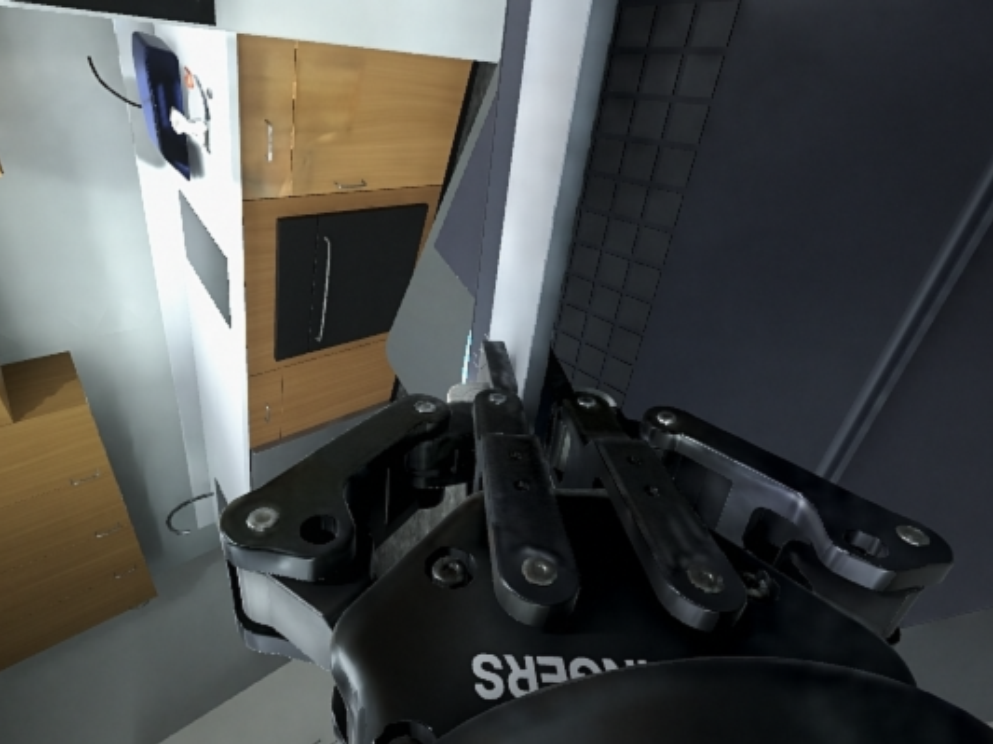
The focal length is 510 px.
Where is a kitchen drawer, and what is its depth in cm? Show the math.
Location: (272, 105)
Edges: (238, 116), (292, 116)
Apparent size = 292 − 238 = 54 px
Real size ≈ 14.4 cm
Distance = focal length × real size / apparent size = 510 × 14.4 / 54 = 136.0 cm
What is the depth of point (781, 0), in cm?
19.8
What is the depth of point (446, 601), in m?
0.076
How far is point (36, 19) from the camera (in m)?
1.440
